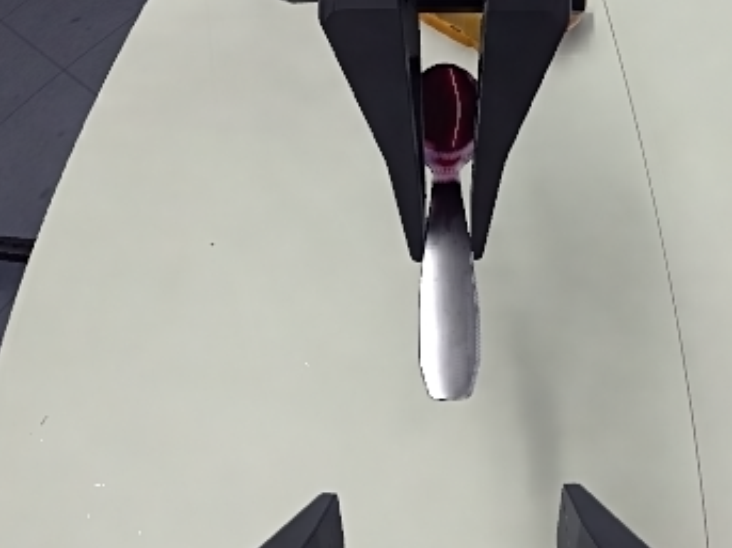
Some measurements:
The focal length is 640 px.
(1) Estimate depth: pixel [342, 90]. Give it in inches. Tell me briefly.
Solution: In camera coordinates, pixel [342, 90] has a depth of 17.2 in.
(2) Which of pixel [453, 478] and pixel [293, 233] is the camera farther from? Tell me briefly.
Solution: When pixel [453, 478] and pixel [293, 233] are compared by camera distance, the farther is pixel [293, 233].
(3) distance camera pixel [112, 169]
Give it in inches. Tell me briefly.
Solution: Pixel [112, 169] lies at roughly 16.8 in from the camera.
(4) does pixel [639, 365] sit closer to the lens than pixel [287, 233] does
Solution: Yep.
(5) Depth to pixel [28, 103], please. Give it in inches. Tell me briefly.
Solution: In this image, the depth of pixel [28, 103] is roughly 67.1 in.
